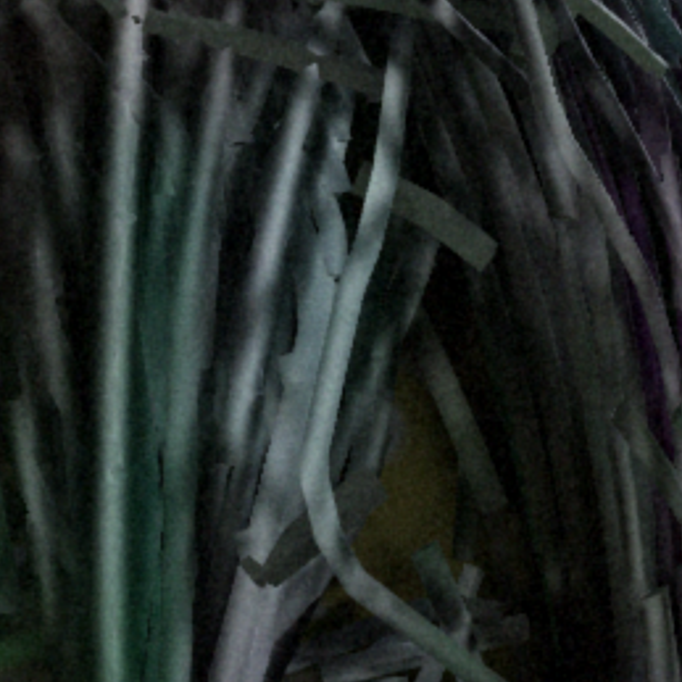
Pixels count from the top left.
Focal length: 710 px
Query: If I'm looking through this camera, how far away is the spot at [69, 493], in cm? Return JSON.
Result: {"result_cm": 7.6}
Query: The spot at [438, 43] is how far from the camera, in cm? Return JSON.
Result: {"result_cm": 8.9}
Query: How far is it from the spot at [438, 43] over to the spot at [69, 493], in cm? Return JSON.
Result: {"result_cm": 7.4}
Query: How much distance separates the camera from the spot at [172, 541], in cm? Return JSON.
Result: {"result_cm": 7.2}
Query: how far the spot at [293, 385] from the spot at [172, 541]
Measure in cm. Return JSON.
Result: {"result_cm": 2.2}
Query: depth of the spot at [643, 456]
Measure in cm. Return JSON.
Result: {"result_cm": 7.2}
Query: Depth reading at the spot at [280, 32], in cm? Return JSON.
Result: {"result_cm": 8.9}
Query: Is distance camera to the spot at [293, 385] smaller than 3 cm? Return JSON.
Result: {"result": false}
